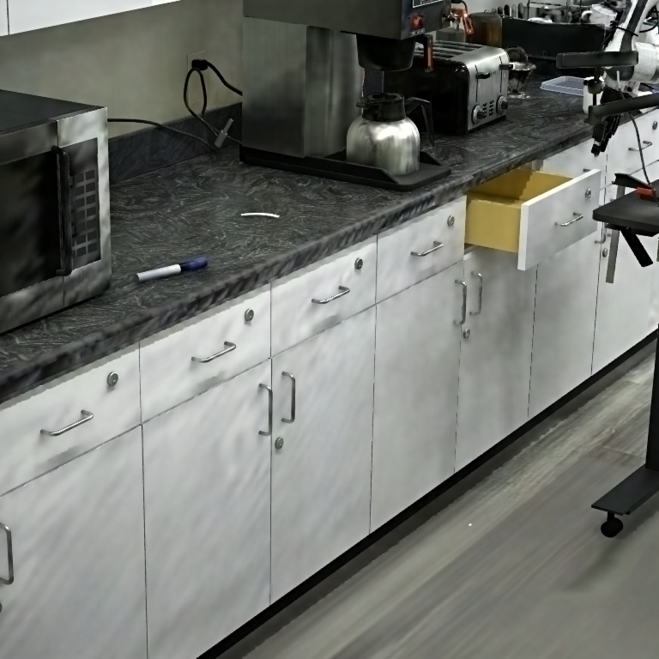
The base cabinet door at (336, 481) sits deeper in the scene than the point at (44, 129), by 3 ft.
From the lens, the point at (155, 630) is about 10 ft away.
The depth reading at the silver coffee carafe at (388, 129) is 12 ft.
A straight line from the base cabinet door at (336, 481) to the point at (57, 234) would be 3 ft long.
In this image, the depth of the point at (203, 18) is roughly 13 ft.
